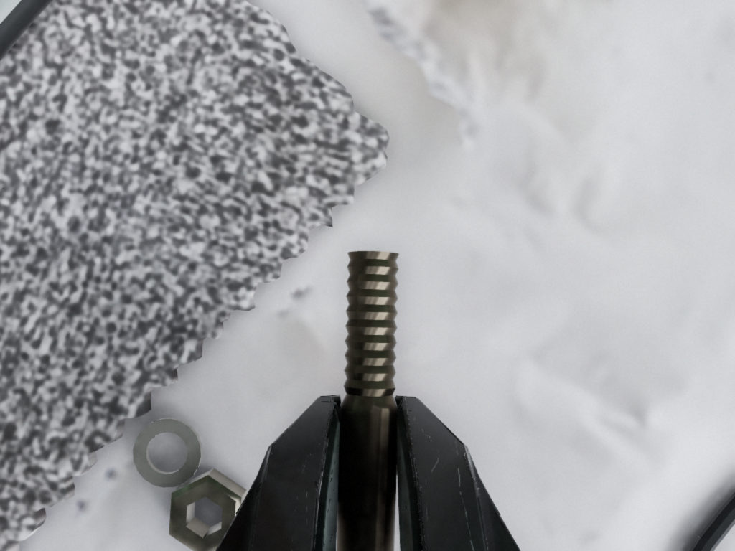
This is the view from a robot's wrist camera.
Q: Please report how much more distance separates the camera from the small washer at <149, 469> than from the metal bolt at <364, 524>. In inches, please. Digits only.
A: 1.1
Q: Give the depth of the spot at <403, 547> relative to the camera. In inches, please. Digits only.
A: 3.8
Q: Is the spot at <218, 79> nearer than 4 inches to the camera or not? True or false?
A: False.
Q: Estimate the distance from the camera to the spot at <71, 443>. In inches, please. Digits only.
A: 5.1
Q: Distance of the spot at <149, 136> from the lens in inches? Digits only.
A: 5.2
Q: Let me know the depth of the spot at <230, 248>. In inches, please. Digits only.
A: 5.2
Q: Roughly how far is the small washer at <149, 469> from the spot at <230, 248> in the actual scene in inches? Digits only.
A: 1.8
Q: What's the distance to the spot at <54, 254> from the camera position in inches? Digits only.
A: 5.2
